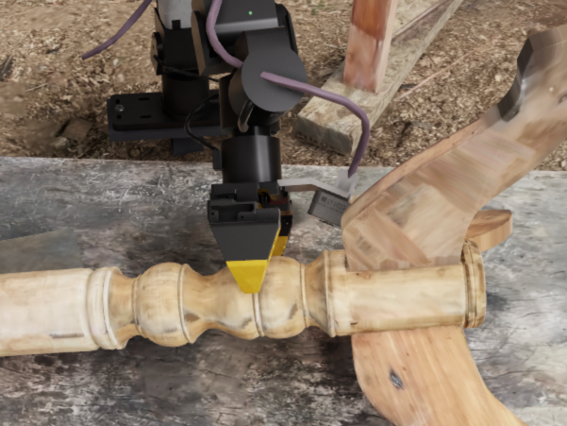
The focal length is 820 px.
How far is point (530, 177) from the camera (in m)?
1.052
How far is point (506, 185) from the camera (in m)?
0.649
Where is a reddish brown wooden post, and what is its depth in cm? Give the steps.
Pixel: (373, 8)
Opposite edges: (351, 14), (394, 22)
Apparent span = sqrt((394 - 351)**2 + (22 - 14)**2) = 44 px
Actual span ~ 6.1 cm
Distance from the camera = focal length * actual span / apparent span = 820 * 6.1 / 44 = 113.7 cm
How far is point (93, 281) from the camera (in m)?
0.750
